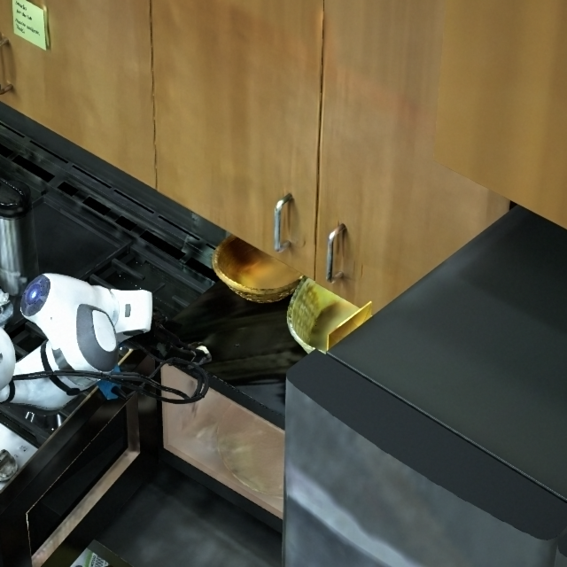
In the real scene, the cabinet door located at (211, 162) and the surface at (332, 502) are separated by 0.9m, point to point.
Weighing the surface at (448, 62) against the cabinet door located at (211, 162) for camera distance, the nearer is the surface at (448, 62).
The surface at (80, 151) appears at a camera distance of 4.0m.
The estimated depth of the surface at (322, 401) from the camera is 2.5m.
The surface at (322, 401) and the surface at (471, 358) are 0.2m apart.
